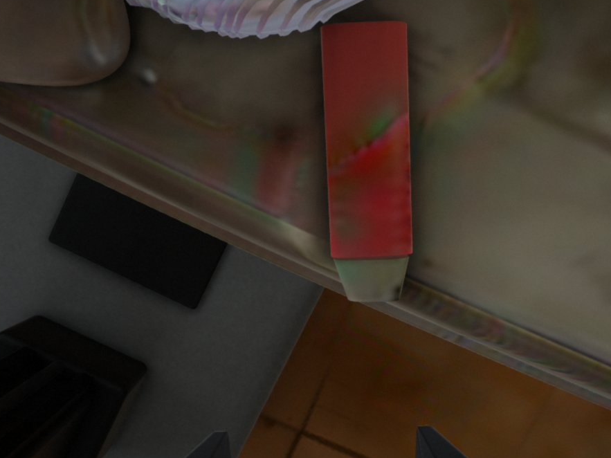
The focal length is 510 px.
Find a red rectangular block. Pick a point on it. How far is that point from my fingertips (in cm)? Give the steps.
Where the fingertips would meet: pixel (323, 452), depth ~ 10.8 cm
Red rectangular block: pixel (363, 67), depth ~ 14.5 cm
Forward = object depth - fingertip depth = 14.5 - 10.8 = 3.7 cm
Right of the fingertips ~ 1.1 cm
Down from the fingertips ~ -9.4 cm
Total distance = sqrt(forward**2 + right**2 + down**2) = sqrt(3.7**2 + 1.1**2 + (-9.4)**2) = 10.2 cm
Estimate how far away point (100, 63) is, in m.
0.147
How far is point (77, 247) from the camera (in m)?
0.628
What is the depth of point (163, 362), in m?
0.657
